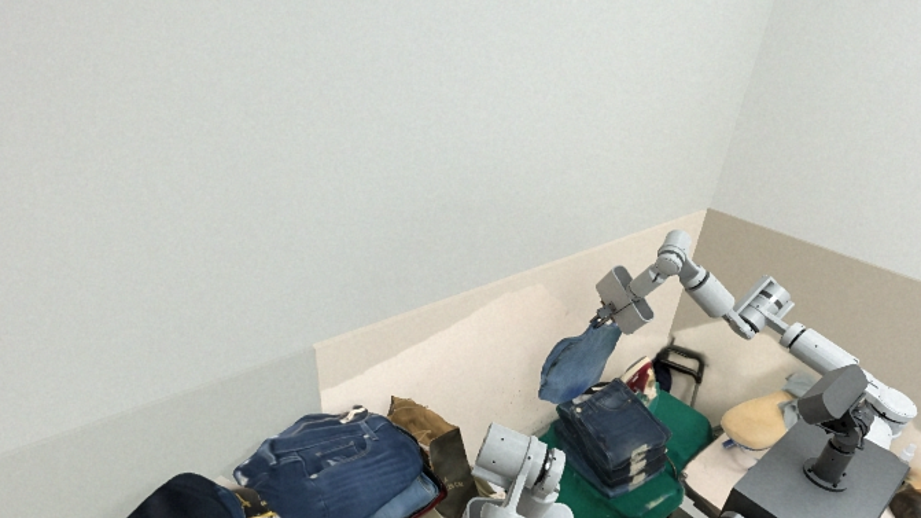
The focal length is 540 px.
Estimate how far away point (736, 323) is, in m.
1.29
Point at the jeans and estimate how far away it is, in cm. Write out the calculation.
Pixel: (309, 482)
Opposite edges: (271, 513), (391, 421)
Span in pixels = sqrt((391 - 271)**2 + (513 - 421)**2) = 151 px
True span ~ 27.5 cm
Distance from the camera = focal length * true span / span in pixels = 540 * 27.5 / 151 = 98.3 cm
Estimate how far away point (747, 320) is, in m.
1.31
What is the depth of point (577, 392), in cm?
164.9
